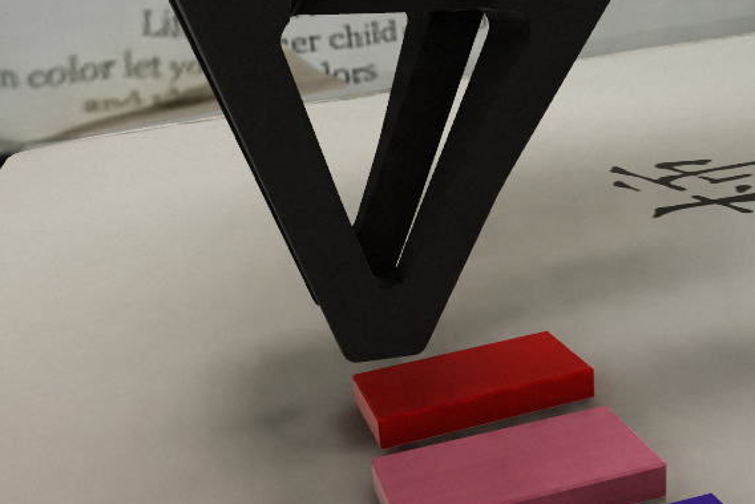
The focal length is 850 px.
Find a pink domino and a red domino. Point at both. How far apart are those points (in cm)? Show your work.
Pink domino: pixel (556, 470), depth: about 13.8 cm
Red domino: pixel (468, 390), depth: about 16.5 cm
Gap in the image plane: about 1.4 cm
Depth gap = 16.5 - 13.8 = 2.7 cm
Distance = sqrt(gap in the image plane^2 + depth gap^2) = sqrt(1.4^2 + 2.7^2) = 3.0 cm
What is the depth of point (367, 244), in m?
0.173
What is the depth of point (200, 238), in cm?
30.4
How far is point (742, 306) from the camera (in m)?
0.204
